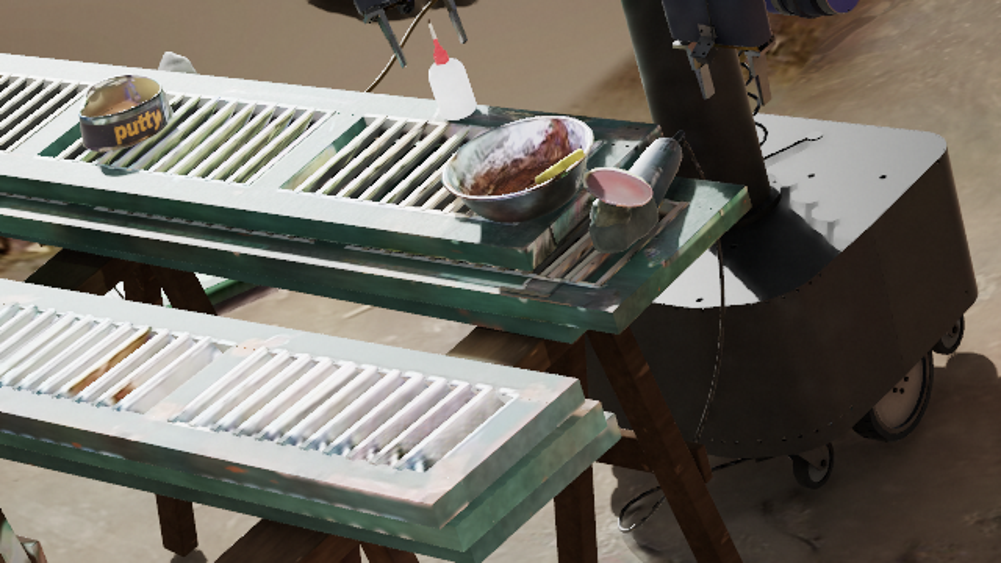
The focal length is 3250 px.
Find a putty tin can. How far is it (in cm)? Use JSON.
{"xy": [130, 110], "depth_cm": 503.4}
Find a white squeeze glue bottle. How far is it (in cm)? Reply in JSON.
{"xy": [452, 86], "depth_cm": 477.8}
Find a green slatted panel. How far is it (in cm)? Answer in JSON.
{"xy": [692, 211], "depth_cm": 447.0}
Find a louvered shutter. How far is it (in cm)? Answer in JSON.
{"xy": [135, 394], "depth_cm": 436.1}
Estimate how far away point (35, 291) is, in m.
4.75
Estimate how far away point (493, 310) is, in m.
4.45
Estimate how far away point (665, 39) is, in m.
5.08
